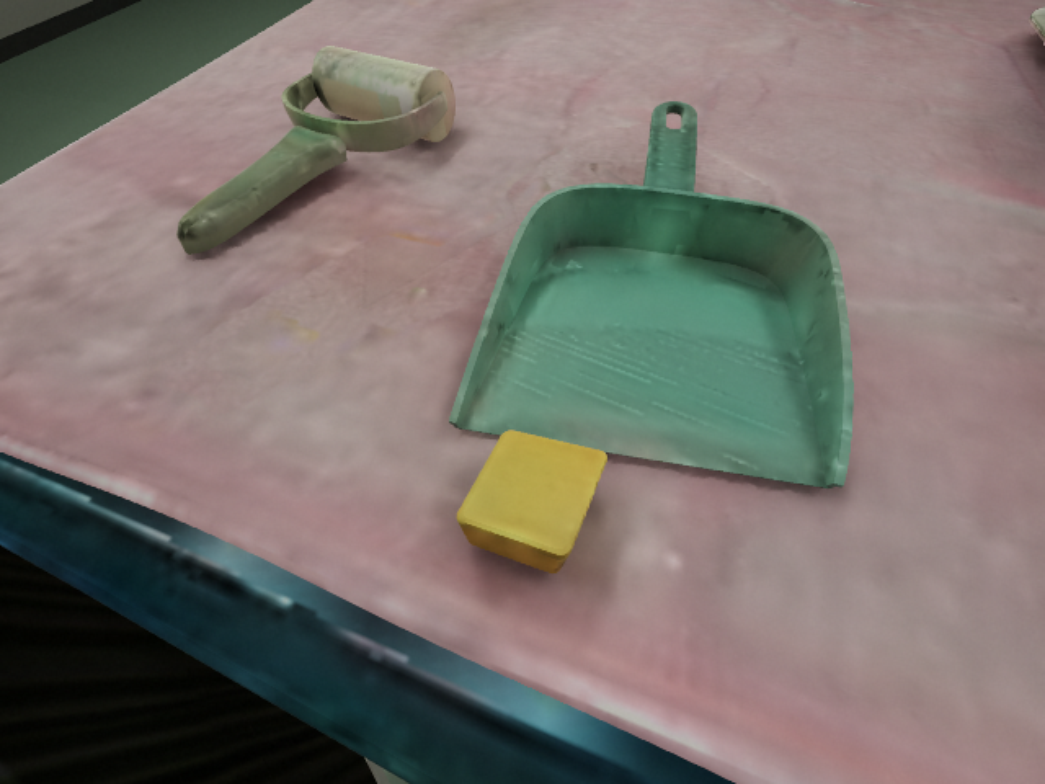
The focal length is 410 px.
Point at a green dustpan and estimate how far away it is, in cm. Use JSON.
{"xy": [755, 294], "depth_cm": 20.0}
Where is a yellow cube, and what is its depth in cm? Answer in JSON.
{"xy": [529, 497], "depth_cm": 12.2}
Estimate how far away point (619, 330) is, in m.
0.191
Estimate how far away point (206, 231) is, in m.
0.235
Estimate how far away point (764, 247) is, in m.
0.200
